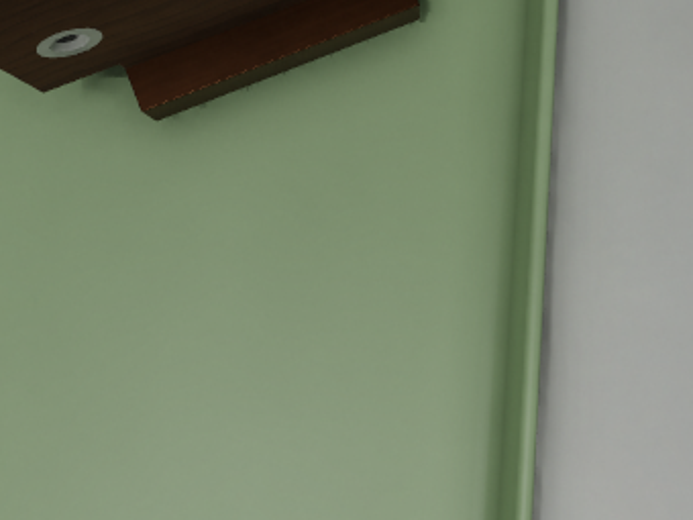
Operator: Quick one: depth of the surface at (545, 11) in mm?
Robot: 212
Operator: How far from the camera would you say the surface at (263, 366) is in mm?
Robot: 230
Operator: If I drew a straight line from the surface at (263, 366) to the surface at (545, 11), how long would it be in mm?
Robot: 109
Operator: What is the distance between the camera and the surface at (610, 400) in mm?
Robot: 223
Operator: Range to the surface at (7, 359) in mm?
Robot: 236
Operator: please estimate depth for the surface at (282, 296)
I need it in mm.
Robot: 231
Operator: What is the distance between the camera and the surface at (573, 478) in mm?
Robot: 223
